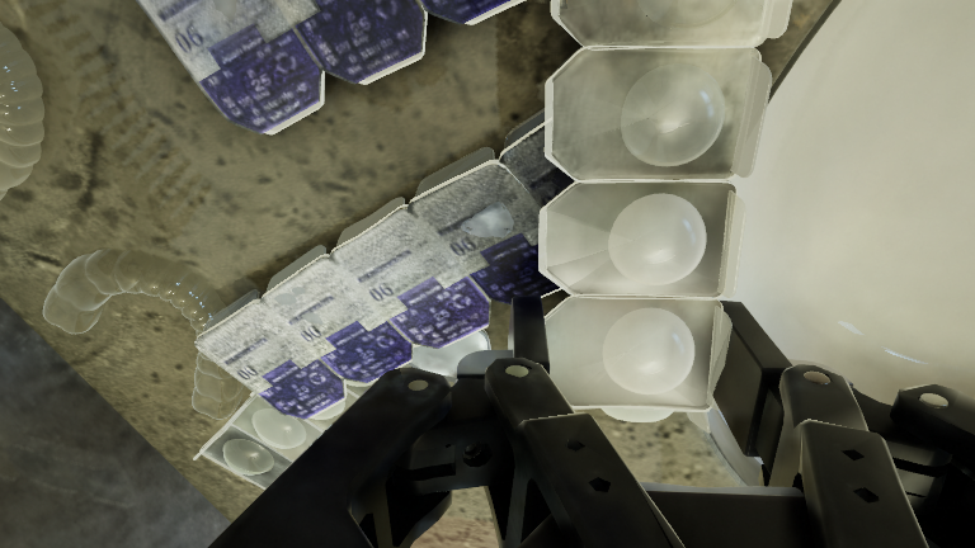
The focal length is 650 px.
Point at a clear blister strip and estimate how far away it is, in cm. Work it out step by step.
Pixel: (689, 127)
Endpoints: (548, 201), (746, 216)
Size in the image = √((746 − 548)² + (216 − 201)²) = 199 px
Actual size ≈ 4.4 cm
Distance from the camera = focal length × actual size ÷ size in the image = 650 × 4.4 ÷ 199 = 14.4 cm
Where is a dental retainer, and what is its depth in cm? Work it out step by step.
Pixel: (74, 292)
Endpoints: (50, 289), (218, 294)
Size in the image = √((218 − 50)² + (294 − 289)²) = 168 px
Actual size ≈ 5.7 cm
Distance from the camera = focal length × actual size ÷ size in the image = 650 × 5.7 ÷ 168 = 22.1 cm
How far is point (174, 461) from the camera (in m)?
0.287
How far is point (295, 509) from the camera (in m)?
0.088
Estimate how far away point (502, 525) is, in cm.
11.6
